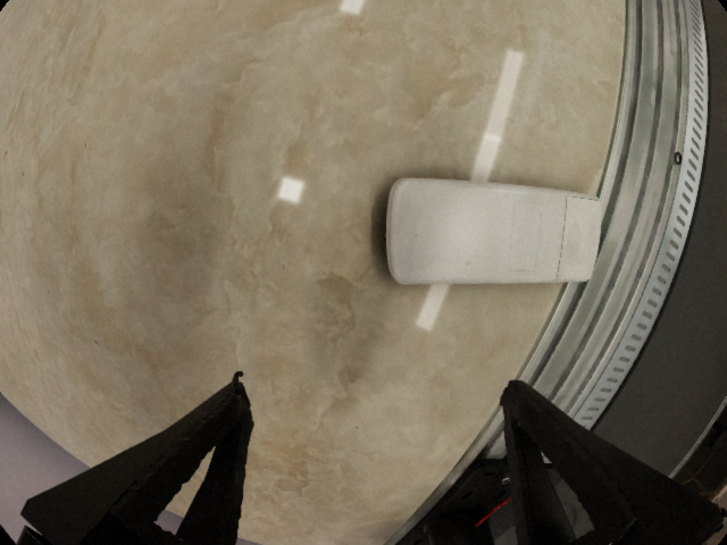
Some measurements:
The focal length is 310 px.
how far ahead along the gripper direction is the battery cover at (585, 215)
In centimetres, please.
About 8.3 cm along the axis.
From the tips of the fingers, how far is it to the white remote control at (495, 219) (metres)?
Roughly 0.104 m.
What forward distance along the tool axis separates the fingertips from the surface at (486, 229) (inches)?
Around 3.0 in forward.
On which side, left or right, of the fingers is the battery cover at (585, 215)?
That's right.
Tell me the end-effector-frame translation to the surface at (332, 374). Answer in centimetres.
In the end effector's frame, the offset from the fingertips to the surface at (332, 374) is 2.7 cm to the left, 6.8 cm down and 7.2 cm forward.
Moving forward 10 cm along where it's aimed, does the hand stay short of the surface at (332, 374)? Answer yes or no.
No.
